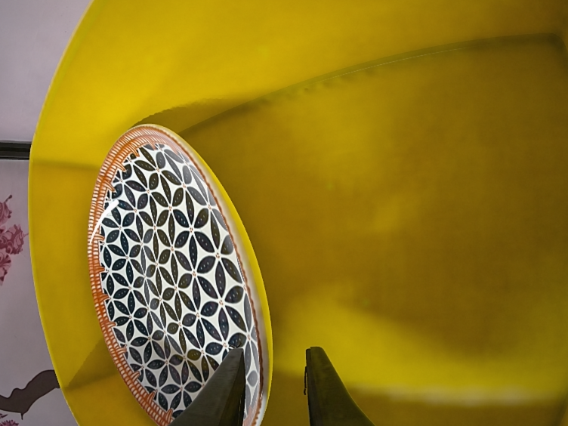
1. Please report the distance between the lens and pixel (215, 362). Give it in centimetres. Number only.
15.2
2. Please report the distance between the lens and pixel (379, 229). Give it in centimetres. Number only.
10.4
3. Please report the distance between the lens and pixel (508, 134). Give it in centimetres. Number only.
7.4
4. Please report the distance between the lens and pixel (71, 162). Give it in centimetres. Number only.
20.8
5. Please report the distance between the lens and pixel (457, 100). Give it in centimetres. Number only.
8.4
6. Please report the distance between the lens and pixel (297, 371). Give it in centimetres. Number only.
12.7
